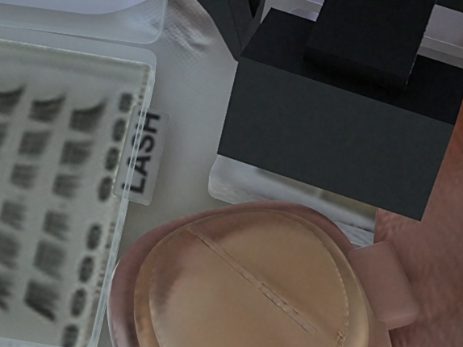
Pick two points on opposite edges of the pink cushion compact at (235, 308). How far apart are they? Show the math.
Physical size ≈ 4.8 cm
Endpoints: (154, 329), (342, 282)
Size in the image = √((342 − 154)² + (329 − 282)²) = 194 px
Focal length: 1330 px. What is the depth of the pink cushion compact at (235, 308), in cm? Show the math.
Distance from the camera = focal length × physical size / size in the image = 1330 × 4.8 / 194 = 32.9 cm
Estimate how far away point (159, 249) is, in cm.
33.8
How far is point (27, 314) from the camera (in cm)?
34.3
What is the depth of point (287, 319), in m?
0.320
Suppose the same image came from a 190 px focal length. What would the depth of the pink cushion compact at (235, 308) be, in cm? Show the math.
Distance from the camera = focal length × physical size / size in the image = 190 × 4.8 / 194 = 4.7 cm
